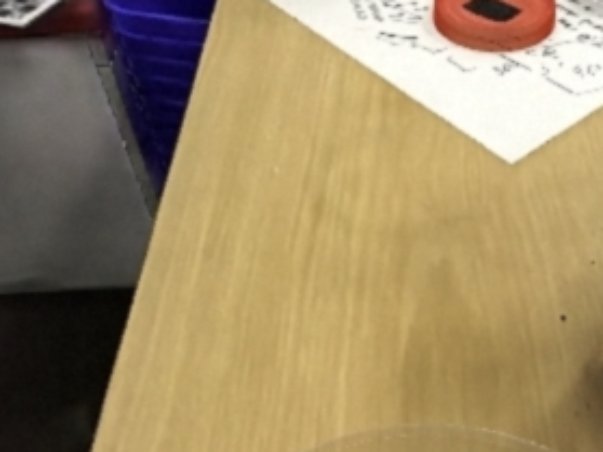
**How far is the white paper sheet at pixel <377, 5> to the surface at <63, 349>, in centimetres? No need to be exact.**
The distance is about 95 centimetres.

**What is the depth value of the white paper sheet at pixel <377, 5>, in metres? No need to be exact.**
The white paper sheet at pixel <377, 5> sits about 0.61 metres away.

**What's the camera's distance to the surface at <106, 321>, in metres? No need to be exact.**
Somewhere near 1.40 metres.

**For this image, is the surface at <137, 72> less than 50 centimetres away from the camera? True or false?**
false

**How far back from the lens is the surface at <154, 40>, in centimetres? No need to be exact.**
Maybe 99 centimetres.

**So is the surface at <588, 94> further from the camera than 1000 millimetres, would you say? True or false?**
false

